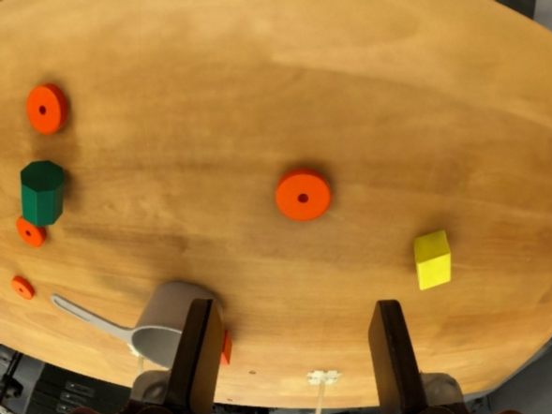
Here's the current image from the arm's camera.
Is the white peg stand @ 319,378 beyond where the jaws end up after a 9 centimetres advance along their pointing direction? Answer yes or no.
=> Yes.
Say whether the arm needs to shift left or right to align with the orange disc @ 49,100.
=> left
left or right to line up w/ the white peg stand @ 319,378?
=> right
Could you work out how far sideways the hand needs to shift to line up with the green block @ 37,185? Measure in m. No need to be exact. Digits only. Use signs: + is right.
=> -0.19
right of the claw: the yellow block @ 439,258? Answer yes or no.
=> Yes.
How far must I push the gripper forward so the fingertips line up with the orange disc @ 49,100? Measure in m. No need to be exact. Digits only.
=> 0.11
